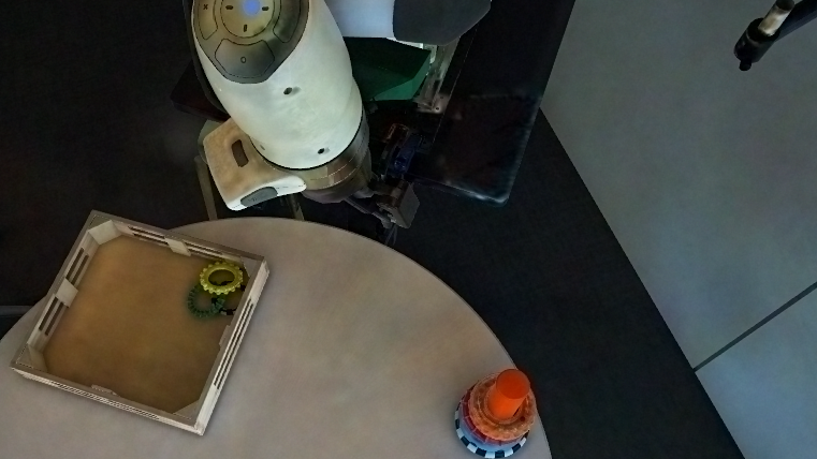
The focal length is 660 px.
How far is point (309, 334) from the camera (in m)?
1.032
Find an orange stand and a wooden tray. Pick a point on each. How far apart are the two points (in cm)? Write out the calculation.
Orange stand: at (499, 403), depth ~ 81.0 cm
Wooden tray: at (111, 317), depth ~ 105.3 cm
Offset across the image ~ 57.3 cm
Depth offset = 105.3 - 81.0 = 24.3 cm
Distance = sqrt(offset across the image**2 + depth offset**2) = sqrt(57.3**2 + 24.3**2) = 62.2 cm
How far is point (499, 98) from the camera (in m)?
1.170
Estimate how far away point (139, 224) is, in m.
1.059
